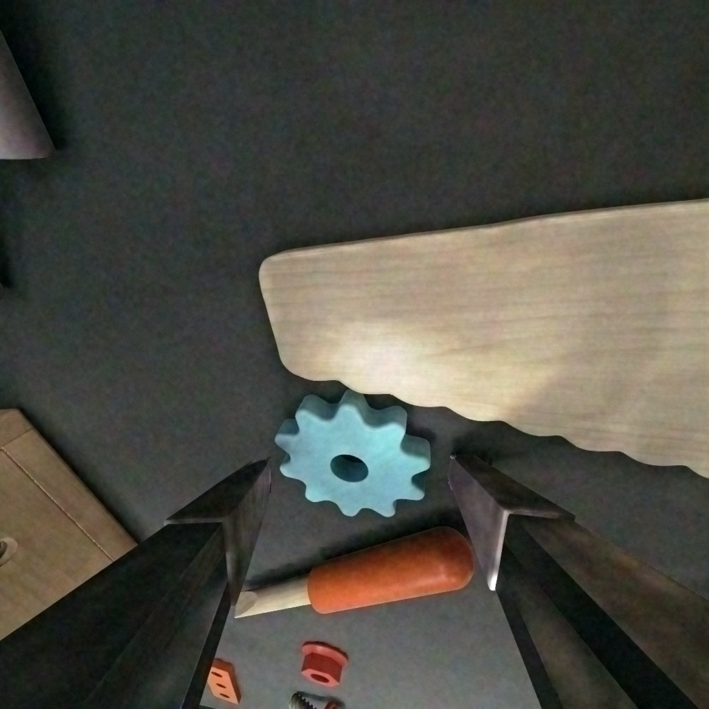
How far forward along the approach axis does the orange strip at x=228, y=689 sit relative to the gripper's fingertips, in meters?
0.027 m
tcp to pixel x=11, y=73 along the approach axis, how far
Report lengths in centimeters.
1.8 cm
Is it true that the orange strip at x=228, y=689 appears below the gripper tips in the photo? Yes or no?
yes
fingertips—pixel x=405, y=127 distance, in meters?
0.090 m
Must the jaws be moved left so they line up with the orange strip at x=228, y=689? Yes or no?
yes
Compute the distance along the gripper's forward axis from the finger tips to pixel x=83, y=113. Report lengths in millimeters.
25 mm
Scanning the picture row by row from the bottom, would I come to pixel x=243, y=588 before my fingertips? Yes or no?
yes
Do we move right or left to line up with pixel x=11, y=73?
left
